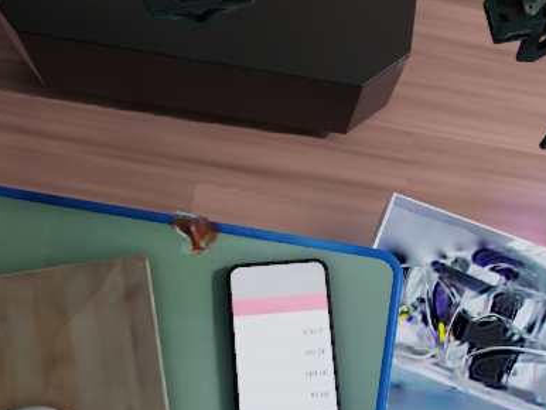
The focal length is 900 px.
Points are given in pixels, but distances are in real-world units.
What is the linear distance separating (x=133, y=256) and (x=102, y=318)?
4.9 centimetres

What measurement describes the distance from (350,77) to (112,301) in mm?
706

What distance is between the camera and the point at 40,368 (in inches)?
24.88

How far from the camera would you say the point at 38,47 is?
51.39 inches

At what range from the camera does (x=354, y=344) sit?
0.663m

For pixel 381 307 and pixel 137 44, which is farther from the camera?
pixel 137 44

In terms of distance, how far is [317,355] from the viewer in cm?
65.0

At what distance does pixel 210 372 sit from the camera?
0.654 metres

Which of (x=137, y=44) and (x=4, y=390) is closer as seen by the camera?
(x=4, y=390)

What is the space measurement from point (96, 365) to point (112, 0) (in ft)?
2.505

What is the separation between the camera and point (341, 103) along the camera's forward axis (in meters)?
1.338

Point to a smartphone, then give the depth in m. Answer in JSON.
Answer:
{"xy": [290, 362], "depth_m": 0.648}

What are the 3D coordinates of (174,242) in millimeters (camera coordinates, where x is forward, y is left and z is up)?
(676, 73, -28)

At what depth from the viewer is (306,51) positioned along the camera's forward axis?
4.178ft

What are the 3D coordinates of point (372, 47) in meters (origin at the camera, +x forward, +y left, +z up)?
(1.280, -0.142, 0.224)

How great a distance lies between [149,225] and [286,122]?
2.610 ft

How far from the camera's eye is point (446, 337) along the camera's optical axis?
1323 mm

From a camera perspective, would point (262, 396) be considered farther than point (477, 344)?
No
